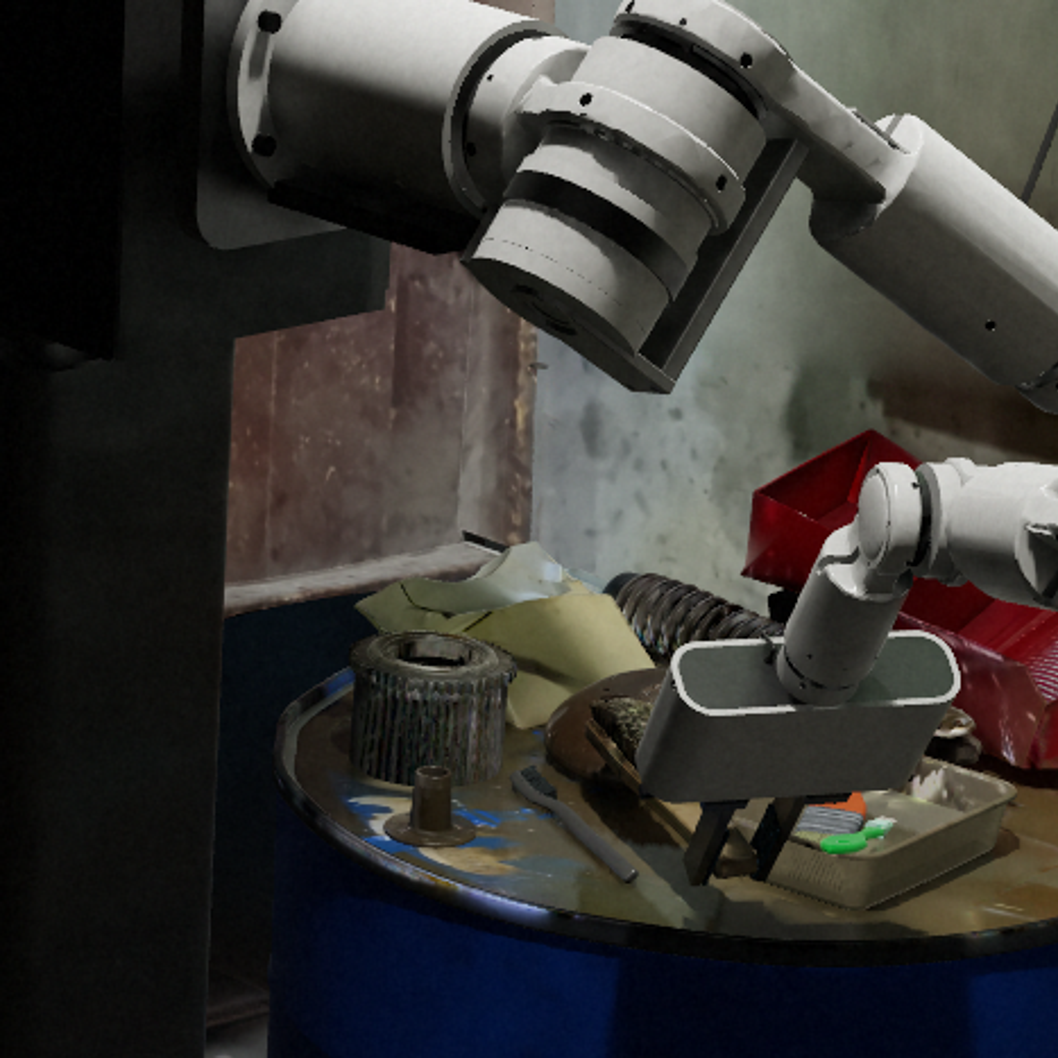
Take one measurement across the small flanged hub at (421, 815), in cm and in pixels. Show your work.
Real span ≈ 4.2 cm
Edges: (385, 832), (450, 802)
Span in pixels = sqrt((450 - 385)^2 + (832 - 802)^2) = 72 px
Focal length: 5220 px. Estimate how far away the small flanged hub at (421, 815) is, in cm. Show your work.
Depth = focal length * real span / span in pixels = 5220 * 4.2 / 72 = 304.5 cm
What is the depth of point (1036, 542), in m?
2.53
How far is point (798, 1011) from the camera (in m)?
2.96
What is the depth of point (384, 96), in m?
2.34
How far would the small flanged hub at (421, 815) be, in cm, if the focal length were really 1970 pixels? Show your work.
Depth = focal length * real span / span in pixels = 1970 * 4.2 / 72 = 114.9 cm
